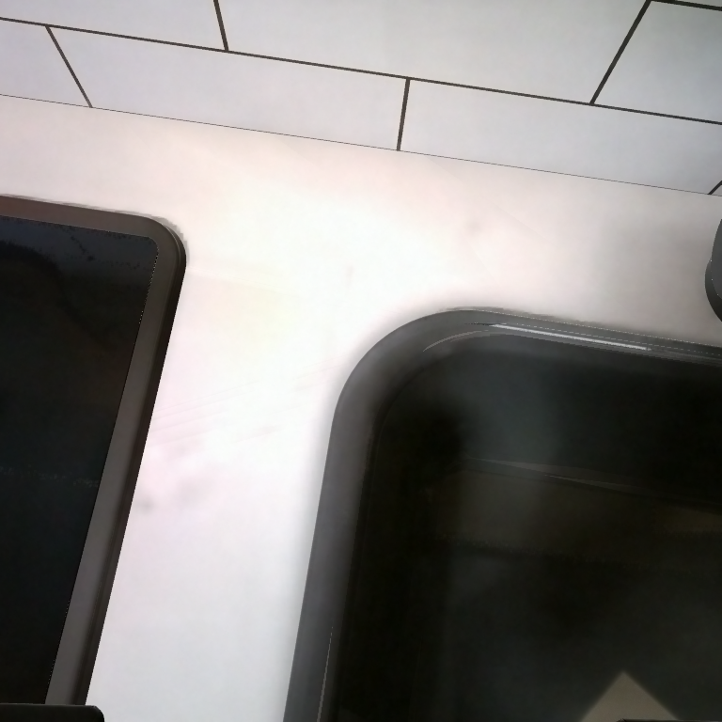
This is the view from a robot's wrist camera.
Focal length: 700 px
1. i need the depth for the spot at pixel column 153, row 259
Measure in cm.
20.6 cm
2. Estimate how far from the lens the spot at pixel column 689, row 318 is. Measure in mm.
209 mm
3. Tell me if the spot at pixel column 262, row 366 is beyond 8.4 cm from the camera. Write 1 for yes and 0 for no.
1
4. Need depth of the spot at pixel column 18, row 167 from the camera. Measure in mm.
217 mm
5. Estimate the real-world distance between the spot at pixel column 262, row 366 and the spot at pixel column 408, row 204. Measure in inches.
2.6 in
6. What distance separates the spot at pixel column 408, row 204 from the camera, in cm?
21.7 cm
